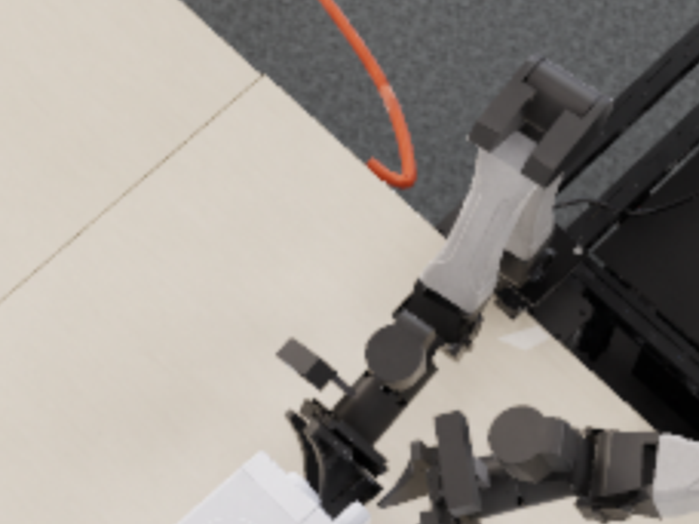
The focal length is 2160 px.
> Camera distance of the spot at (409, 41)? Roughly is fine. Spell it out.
Eleven feet
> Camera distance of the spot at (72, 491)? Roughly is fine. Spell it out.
Eight feet
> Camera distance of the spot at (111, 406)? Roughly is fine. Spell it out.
Eight feet
